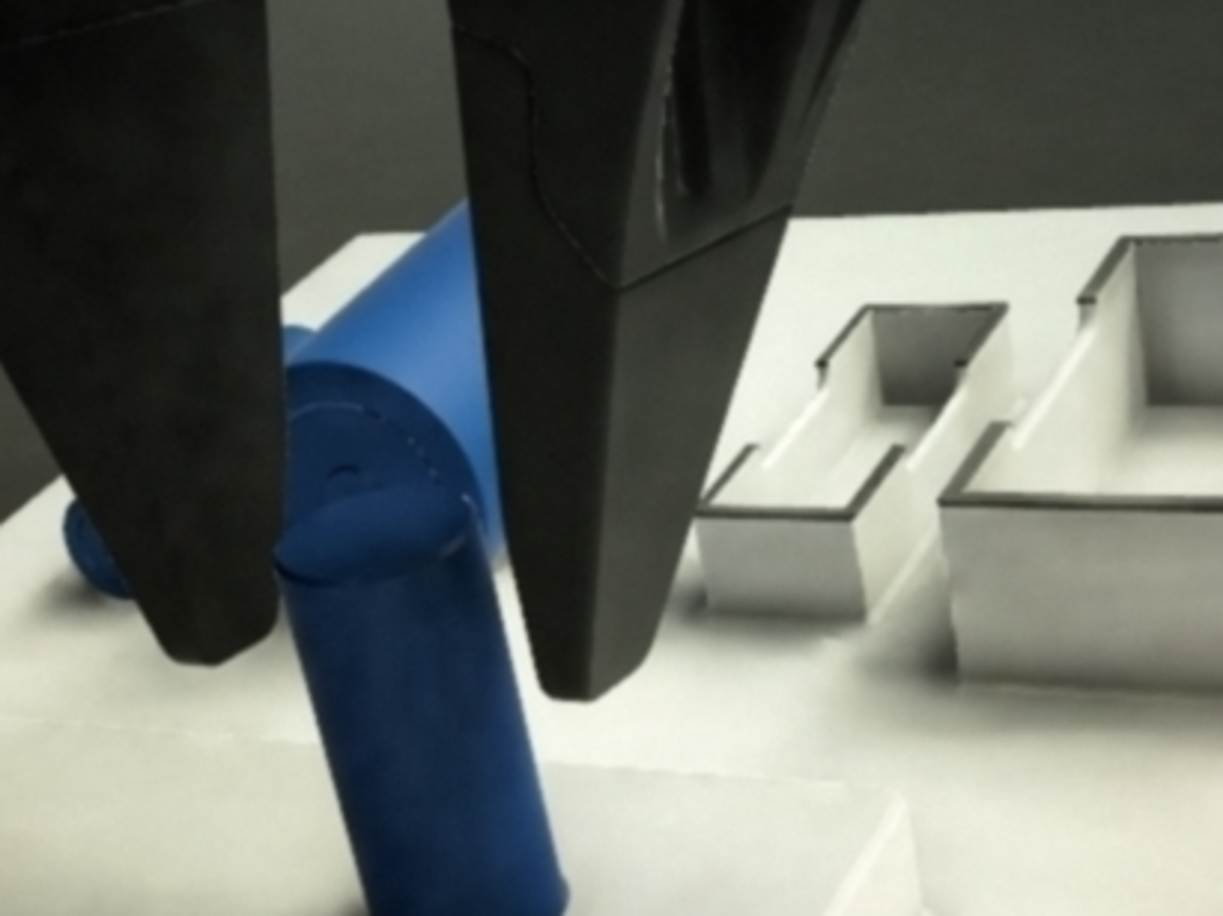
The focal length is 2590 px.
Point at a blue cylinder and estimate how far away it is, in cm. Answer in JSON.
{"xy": [356, 577], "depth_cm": 19.4}
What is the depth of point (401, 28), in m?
0.550
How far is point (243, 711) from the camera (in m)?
0.287
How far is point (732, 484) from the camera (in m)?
0.281
